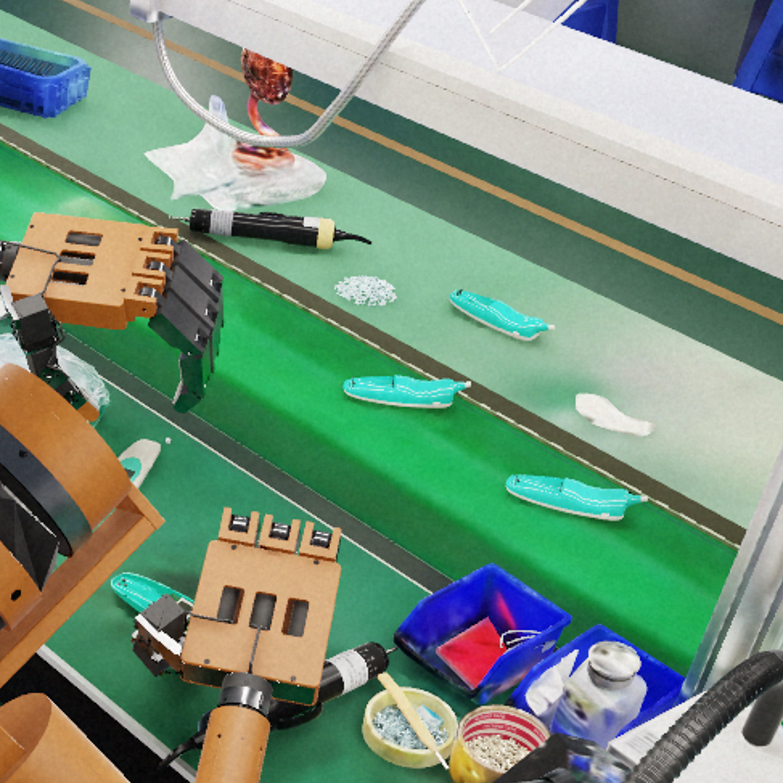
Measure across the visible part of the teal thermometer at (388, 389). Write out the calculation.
Physical size ≈ 13.0 cm
Endpoints: (344, 386), (453, 395)
Size in pixels = √((453 − 344)² + (395 − 386)²) = 109 px
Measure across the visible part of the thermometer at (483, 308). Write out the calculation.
Physical size ≈ 13.4 cm
Endpoints: (450, 294), (540, 333)
Size in pixels = √((540 − 450)² + (333 − 294)²) = 98 px
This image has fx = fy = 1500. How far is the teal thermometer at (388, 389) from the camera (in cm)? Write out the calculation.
Depth = focal length × physical size / size in pixels = 1500 × 13.0 / 109 = 178.9 cm
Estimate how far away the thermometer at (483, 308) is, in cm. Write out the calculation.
Depth = focal length × physical size / size in pixels = 1500 × 13.4 / 98 = 205.1 cm
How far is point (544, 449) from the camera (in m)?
1.762
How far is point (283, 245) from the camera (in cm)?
213.4
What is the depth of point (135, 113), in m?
2.485
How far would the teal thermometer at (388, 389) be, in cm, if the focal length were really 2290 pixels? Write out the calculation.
Depth = focal length × physical size / size in pixels = 2290 × 13.0 / 109 = 273.1 cm
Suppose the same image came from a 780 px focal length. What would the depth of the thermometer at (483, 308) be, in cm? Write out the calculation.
Depth = focal length × physical size / size in pixels = 780 × 13.4 / 98 = 106.7 cm
